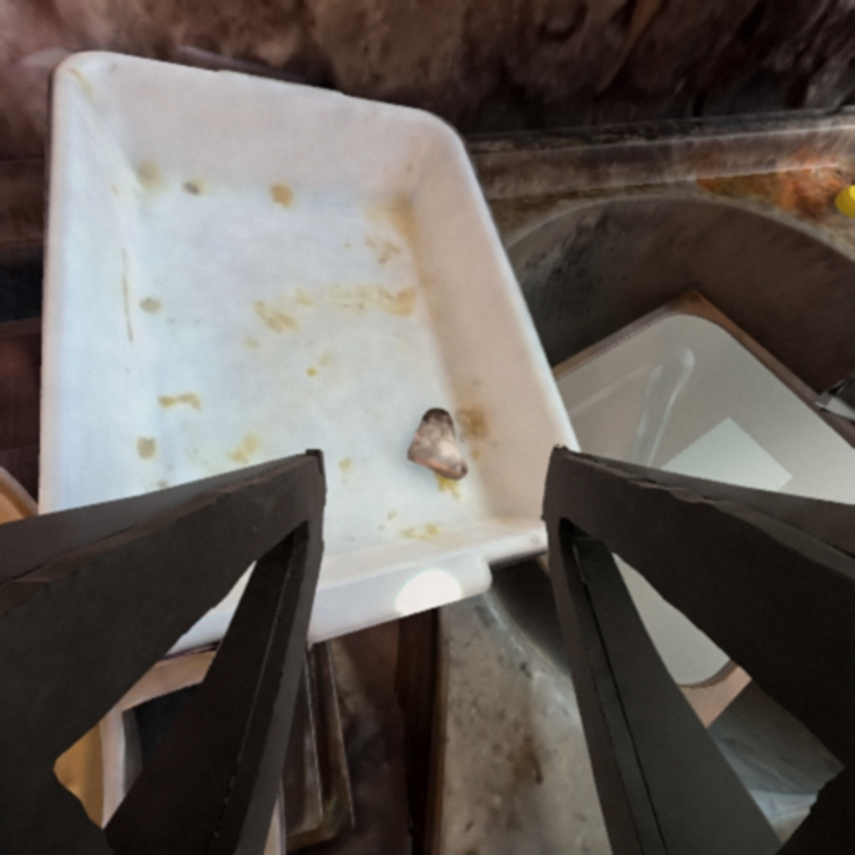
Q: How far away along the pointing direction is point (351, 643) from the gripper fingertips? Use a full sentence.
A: The forward distance from the fingertips along the gripper's pointing direction to point (351, 643) is 144 millimetres.
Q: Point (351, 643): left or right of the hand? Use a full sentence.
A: To line up with point (351, 643), the gripper must shift left.
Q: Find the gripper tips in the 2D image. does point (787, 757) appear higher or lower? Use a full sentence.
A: In the 2D image, point (787, 757) appears lower than the gripper tips.
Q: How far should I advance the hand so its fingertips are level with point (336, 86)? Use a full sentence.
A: The remaining forward travel before the fingers are even with point (336, 86) is 305 millimetres.
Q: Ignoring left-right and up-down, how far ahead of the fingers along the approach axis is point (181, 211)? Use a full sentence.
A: In the pointing direction, the distance still to close between the jaws and point (181, 211) is 248 millimetres.
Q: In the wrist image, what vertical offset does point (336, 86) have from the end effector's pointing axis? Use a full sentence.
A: To bring the jaws onto point (336, 86) vertically in the wrist view, the gripper should travel 120 millimetres up.
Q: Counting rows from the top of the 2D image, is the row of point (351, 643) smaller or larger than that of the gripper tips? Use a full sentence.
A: The row number is larger for point (351, 643).
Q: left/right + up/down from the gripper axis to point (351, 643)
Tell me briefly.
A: Move the gripper 55 millimetres left and 232 millimetres down.
